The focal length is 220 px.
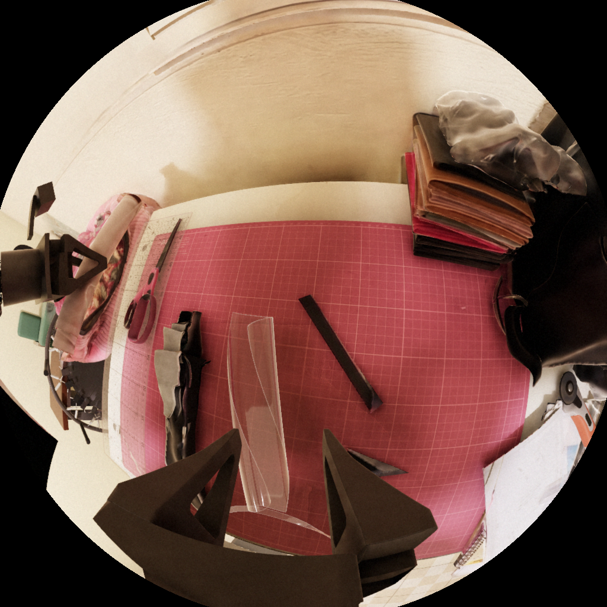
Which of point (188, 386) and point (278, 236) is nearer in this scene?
point (188, 386)

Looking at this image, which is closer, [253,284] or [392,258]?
[392,258]

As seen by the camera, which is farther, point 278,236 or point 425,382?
point 278,236

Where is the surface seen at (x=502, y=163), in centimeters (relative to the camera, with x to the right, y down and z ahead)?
(16.3, -11.5, 9.8)

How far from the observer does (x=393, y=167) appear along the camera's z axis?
282mm

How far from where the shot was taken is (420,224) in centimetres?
18.0

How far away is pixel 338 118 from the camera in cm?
21.6

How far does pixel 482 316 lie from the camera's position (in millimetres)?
192

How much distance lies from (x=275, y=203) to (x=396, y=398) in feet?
0.964

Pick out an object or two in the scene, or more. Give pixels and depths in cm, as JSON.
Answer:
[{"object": "pink scissors", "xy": [140, 310], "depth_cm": 27.3}, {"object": "folded tan sheet", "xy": [512, 205], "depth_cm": 11.0}, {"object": "crumpled plastic bag", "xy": [482, 138], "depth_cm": 8.5}, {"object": "clear plastic sheet", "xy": [260, 475], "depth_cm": 17.6}]

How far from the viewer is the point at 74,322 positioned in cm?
15.3

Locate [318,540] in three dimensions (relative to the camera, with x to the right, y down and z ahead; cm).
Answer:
(1.9, 29.1, 15.5)

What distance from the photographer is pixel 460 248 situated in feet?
0.606

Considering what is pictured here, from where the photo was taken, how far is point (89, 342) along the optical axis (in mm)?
318

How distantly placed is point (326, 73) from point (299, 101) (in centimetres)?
5.5

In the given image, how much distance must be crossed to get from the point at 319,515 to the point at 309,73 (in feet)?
1.680

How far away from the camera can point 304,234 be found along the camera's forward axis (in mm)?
264

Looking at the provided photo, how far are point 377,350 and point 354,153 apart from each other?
0.282m
